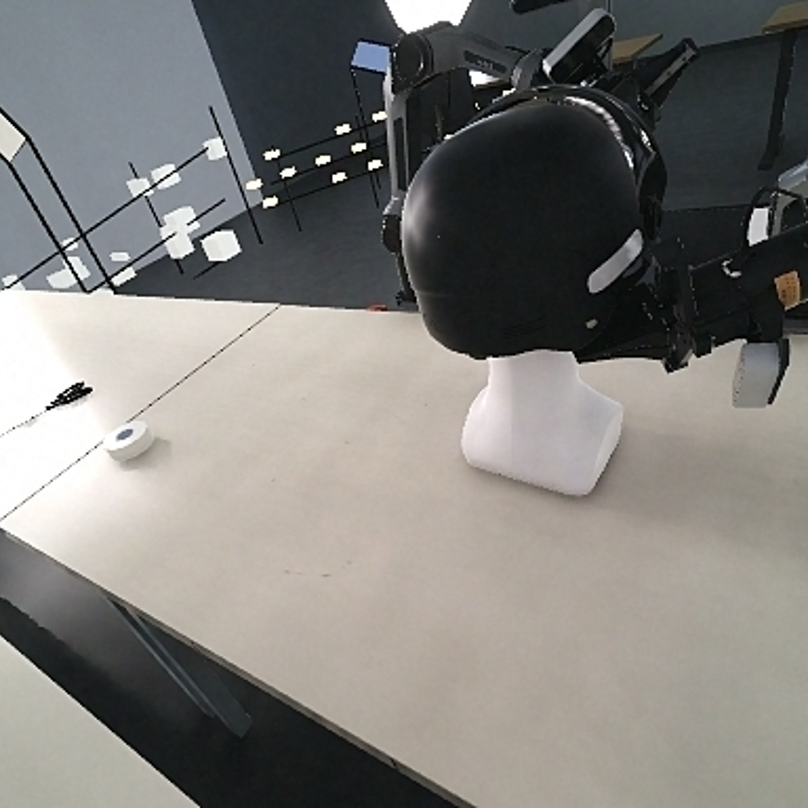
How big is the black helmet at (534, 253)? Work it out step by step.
Physical size ~ 22.4 cm
Edges: (534, 86), (534, 351)
Apparent size = 351 - 86 = 265 px
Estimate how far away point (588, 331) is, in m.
0.454
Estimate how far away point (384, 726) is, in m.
0.450
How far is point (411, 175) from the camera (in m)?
0.911
